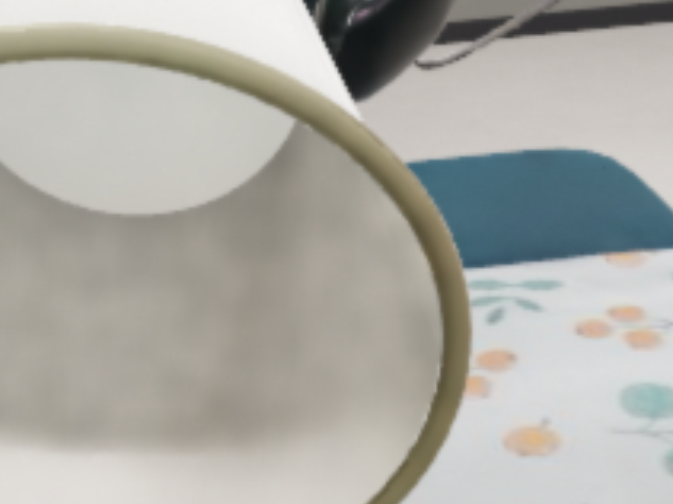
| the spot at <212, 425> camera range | 5.8 inches |
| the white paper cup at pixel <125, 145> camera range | 6.9 inches |
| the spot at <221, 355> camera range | 6.2 inches |
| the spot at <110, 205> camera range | 7.1 inches |
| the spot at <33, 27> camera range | 3.5 inches |
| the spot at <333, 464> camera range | 5.2 inches |
